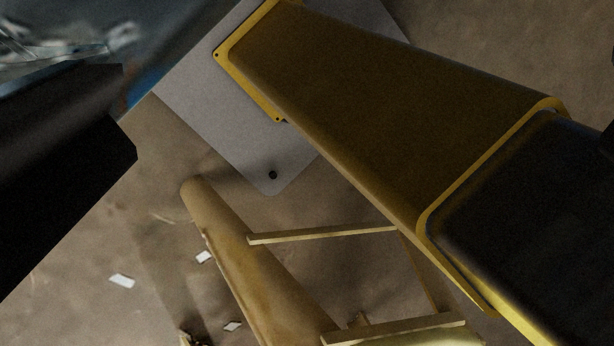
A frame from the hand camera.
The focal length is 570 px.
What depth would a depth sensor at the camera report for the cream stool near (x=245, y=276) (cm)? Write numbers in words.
ninety-three centimetres
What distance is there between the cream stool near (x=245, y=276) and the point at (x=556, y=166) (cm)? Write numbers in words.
sixty-one centimetres
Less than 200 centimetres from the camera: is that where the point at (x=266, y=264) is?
yes
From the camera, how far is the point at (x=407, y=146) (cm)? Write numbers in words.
fifty-three centimetres
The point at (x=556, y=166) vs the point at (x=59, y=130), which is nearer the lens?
the point at (x=59, y=130)
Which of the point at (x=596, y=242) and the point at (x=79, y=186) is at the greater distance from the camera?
the point at (x=596, y=242)
